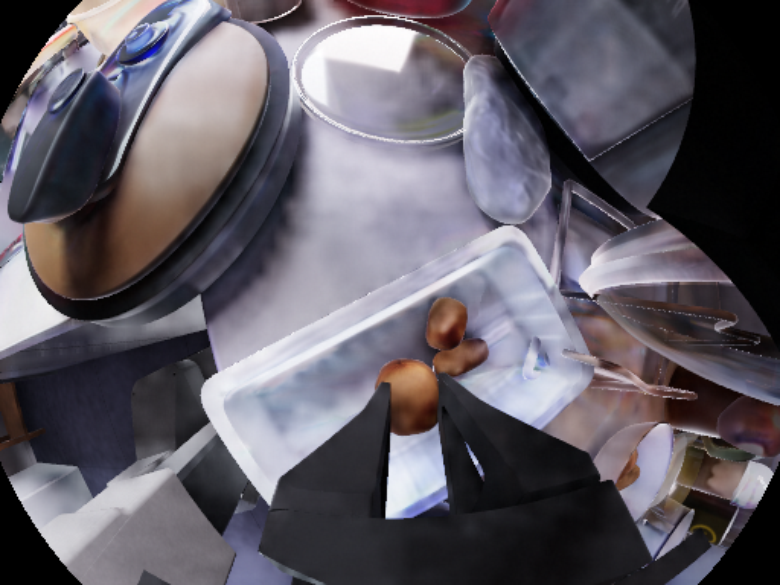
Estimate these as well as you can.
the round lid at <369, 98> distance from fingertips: 21.5 cm.
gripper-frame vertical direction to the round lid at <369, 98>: Up.
